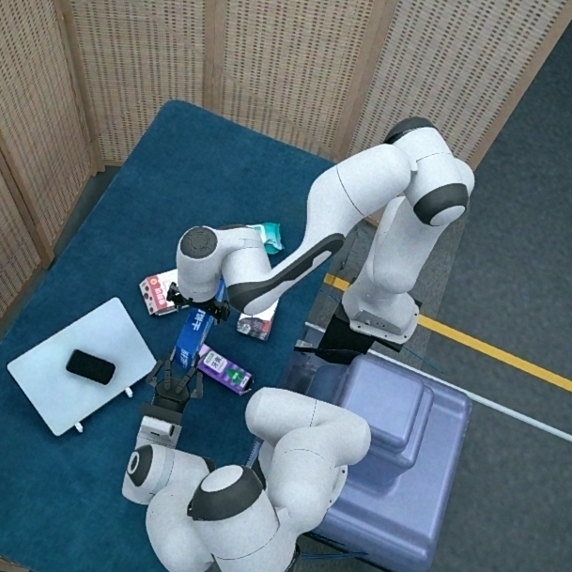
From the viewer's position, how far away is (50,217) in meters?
2.374

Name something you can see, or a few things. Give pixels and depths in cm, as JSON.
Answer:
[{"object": "black rectangular block", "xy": [78, 363], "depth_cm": 145.2}, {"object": "purple long box", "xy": [217, 363], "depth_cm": 160.1}, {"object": "white rectangular panel", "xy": [112, 329], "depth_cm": 150.5}]

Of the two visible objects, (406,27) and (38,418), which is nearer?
(38,418)

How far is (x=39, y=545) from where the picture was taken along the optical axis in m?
1.389

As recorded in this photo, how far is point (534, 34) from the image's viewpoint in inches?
66.75

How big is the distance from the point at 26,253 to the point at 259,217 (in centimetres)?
98.4

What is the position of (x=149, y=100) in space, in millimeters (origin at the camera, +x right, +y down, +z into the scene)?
(-523, -715, 2351)

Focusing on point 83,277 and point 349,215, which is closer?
point 349,215

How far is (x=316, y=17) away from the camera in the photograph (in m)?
1.961

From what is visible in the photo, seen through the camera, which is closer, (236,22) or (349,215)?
(349,215)

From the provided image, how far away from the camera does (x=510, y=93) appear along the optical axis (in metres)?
1.872

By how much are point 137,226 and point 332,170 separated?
85.8cm

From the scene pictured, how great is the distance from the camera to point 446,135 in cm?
213.1

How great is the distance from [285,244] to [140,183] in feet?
1.580

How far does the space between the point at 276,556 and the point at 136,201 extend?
47.66 inches

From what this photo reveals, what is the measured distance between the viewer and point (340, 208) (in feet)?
3.614

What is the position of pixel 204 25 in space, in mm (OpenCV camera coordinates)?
(-274, -871, 2049)

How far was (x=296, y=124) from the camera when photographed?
7.878ft
